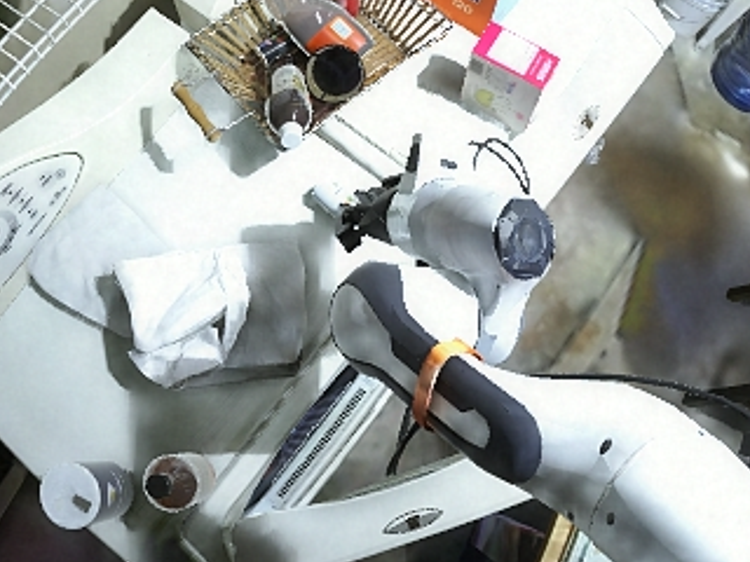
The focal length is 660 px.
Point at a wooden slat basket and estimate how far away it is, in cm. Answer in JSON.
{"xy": [378, 64], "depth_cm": 100.7}
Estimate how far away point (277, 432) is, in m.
0.929
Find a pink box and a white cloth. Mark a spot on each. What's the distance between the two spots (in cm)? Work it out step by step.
Pink box: pixel (512, 69), depth ≈ 88.3 cm
White cloth: pixel (254, 319), depth ≈ 89.7 cm
Offset in the image plane ≈ 50.6 cm
Depth offset = 89.7 - 88.3 = 1.4 cm
Distance = sqrt(offset in the image plane^2 + depth offset^2) = sqrt(50.6^2 + 1.4^2) = 50.6 cm
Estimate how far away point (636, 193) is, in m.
2.025
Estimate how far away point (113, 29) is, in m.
1.220
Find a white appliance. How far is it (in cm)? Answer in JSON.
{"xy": [561, 134], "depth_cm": 107.9}
